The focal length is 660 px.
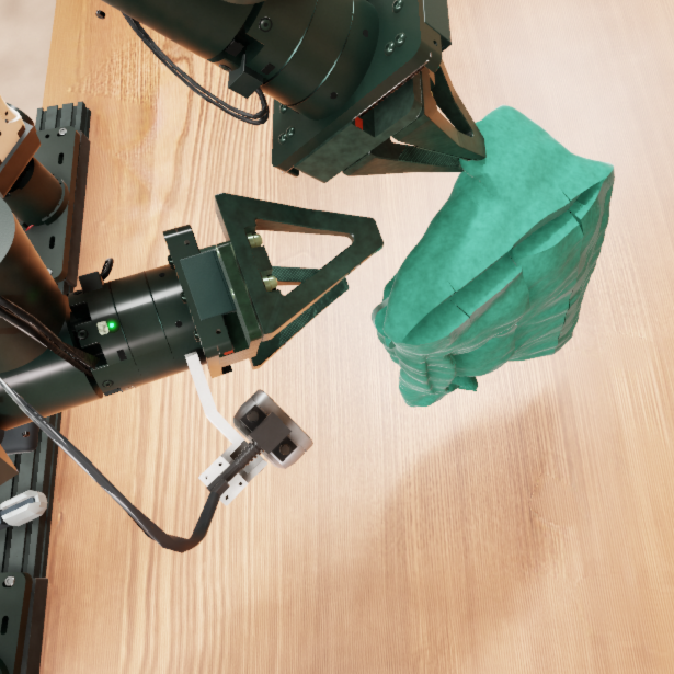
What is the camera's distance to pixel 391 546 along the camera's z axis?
1.948ft

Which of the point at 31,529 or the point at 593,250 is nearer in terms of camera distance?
the point at 593,250

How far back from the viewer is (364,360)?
0.66 metres

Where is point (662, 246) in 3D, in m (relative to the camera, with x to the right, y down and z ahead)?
(0.327, -0.091, 0.646)

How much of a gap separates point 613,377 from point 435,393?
0.689 feet

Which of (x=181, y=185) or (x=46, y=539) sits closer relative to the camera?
(x=46, y=539)

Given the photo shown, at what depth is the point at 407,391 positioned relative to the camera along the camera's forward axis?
1.702 feet

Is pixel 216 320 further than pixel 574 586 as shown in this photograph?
No

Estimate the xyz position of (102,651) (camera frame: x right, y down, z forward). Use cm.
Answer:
(-21.5, 28.9, 60.9)

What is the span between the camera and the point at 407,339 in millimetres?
374

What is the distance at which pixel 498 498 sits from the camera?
59.1cm

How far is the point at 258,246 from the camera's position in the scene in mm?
306

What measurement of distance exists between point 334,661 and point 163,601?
17.0 centimetres

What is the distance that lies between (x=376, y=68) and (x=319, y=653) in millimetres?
491

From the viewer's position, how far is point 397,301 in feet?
1.21

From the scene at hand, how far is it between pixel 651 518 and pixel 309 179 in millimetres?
495

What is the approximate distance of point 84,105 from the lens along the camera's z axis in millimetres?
832
